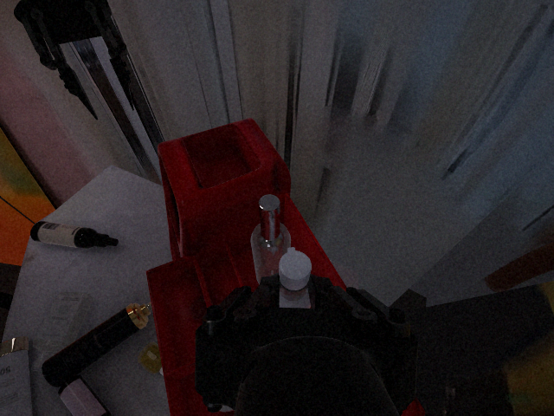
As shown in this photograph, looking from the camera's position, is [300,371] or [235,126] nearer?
[300,371]

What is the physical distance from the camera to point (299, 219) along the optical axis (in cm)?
28.3

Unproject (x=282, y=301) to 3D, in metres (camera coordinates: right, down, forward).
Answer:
(0.005, 0.078, 0.224)

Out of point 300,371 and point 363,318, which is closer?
point 300,371

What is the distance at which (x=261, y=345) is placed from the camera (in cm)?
10.2

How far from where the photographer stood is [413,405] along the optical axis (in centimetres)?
18.7

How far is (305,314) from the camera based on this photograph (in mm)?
130

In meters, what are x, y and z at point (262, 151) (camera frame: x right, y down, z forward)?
(-0.016, -0.063, 0.298)

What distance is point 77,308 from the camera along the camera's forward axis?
42.5 centimetres

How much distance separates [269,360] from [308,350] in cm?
1.2

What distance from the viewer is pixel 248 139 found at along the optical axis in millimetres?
311

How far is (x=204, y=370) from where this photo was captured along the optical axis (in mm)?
105

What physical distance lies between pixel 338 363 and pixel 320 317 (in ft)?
0.178

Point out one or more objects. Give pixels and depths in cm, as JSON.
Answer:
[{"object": "navy bottle", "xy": [83, 357], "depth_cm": 37.4}, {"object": "pink-labeled brown bottle", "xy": [79, 406], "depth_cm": 34.6}, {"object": "black bottle", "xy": [57, 233], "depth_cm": 49.3}]

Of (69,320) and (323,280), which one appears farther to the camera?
(69,320)

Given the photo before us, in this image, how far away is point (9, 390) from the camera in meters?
0.366

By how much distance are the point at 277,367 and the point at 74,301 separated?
0.496 m

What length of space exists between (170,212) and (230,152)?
0.366 feet
